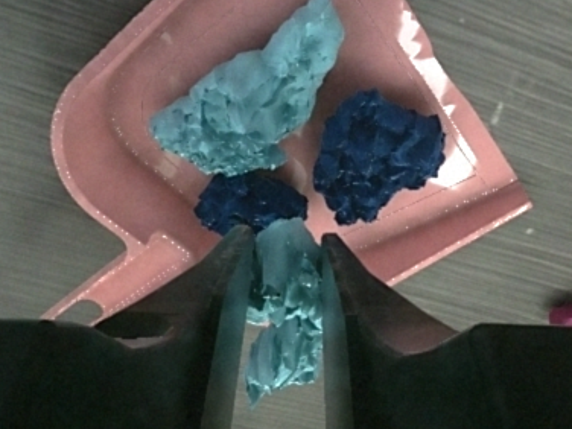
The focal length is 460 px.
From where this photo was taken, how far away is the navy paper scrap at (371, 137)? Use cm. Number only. 15
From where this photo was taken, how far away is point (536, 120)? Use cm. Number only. 16
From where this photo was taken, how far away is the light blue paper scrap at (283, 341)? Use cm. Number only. 16
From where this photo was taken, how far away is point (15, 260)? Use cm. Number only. 25
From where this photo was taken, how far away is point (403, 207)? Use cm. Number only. 19
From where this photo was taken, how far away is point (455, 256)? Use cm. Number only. 22
